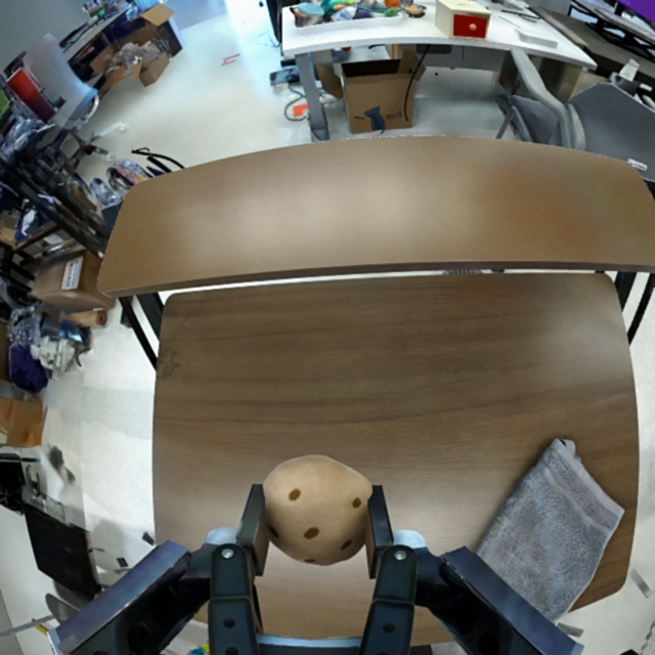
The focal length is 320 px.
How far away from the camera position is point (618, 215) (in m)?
0.214

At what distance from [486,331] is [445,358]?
5.9cm

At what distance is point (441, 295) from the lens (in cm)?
35.2

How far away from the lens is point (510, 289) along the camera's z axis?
0.341m

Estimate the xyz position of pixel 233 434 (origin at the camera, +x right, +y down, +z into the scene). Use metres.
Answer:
(-0.106, 0.121, 0.339)

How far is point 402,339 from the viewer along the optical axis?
34.4 cm

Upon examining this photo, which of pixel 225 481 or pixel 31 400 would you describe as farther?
pixel 31 400

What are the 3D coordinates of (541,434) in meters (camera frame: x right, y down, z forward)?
(0.237, 0.118, 0.288)

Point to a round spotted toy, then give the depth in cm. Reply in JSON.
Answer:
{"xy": [326, 516], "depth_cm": 10.7}

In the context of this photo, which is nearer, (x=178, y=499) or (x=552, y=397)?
(x=552, y=397)

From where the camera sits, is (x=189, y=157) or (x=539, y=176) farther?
(x=189, y=157)

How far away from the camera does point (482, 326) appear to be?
0.334 m

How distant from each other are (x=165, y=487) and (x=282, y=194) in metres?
0.360

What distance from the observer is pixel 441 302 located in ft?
1.145

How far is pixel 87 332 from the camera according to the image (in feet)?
4.155

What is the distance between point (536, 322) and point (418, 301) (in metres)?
0.149

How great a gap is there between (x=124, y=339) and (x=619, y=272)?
158.2 cm

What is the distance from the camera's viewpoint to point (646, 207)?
0.694 ft
